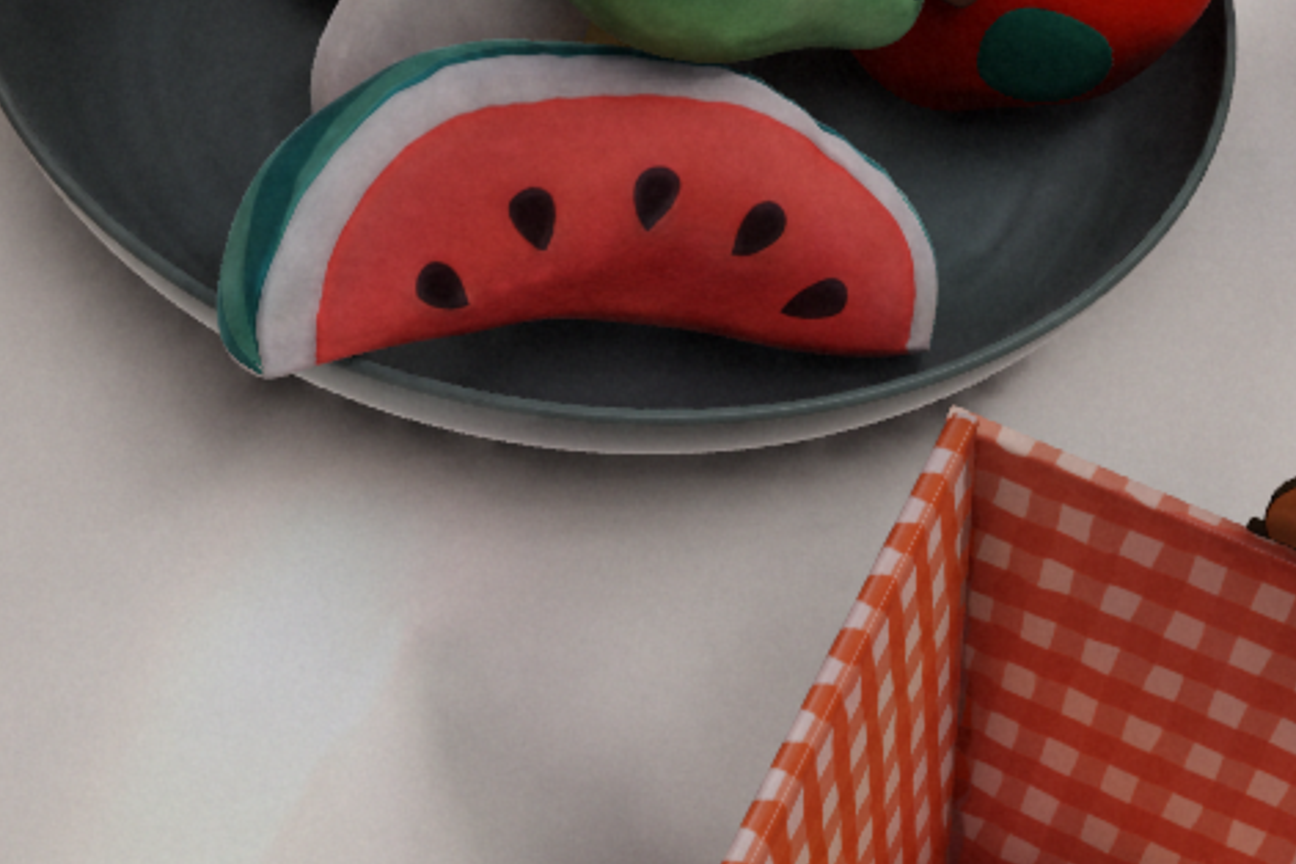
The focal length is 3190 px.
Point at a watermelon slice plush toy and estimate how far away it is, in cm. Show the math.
Location: (670, 232)
Edges: (236, 214), (902, 190)
Apparent span = √((902 - 236)² + (214 - 190)²) = 666 px
Real span ≈ 12.2 cm
Distance = focal length × real span / apparent span = 3190 × 12.2 / 666 = 58.4 cm
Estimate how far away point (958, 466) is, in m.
0.467
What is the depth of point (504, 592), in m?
0.563
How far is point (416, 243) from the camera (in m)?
0.536
